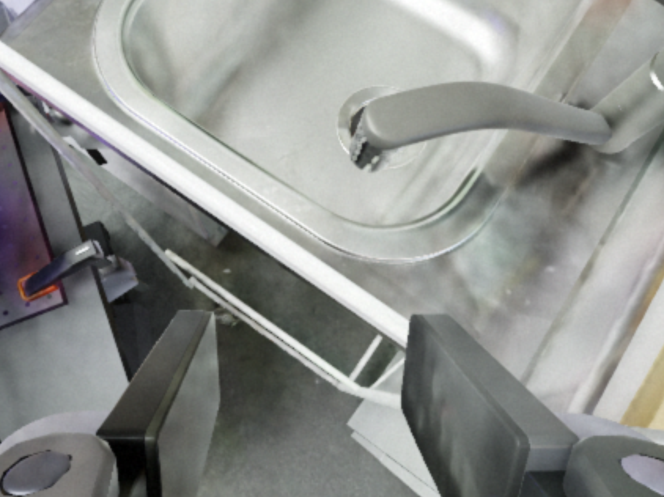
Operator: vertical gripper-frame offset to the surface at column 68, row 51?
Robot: Up 12.7 centimeters
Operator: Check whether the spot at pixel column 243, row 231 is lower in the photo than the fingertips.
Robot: No
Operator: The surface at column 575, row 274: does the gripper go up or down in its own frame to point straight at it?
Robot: Down
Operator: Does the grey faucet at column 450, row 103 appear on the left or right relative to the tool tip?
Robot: Right
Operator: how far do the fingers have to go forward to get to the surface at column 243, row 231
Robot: About 19.2 centimeters
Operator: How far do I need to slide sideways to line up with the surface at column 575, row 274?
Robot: Right 22.7 centimeters
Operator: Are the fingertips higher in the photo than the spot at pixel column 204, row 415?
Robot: Yes
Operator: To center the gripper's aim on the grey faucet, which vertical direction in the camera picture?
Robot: Up
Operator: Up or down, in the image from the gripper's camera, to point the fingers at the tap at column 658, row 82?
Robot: Up
